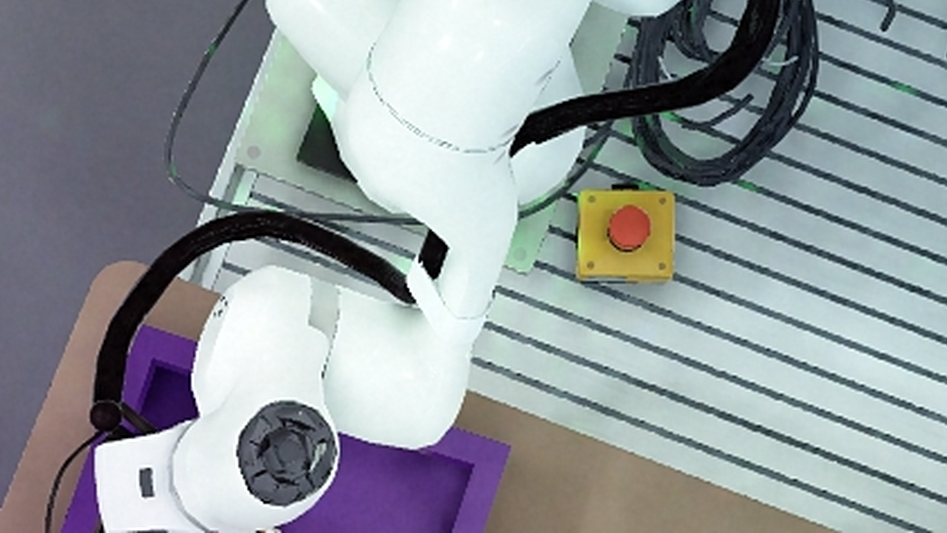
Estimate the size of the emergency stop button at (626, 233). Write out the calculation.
True size ≈ 7.7 cm
Edges: (575, 233), (674, 233)
Size in the image = 674 − 575 = 99 px
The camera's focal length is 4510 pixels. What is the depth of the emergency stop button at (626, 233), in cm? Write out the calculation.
Depth = focal length × true size / size in the image = 4510 × 7.7 / 99 = 350.8 cm
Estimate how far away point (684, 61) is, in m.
3.629
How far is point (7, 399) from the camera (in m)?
4.283
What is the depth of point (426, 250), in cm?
307.2
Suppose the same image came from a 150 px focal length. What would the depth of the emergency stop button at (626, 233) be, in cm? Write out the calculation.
Depth = focal length × true size / size in the image = 150 × 7.7 / 99 = 11.7 cm
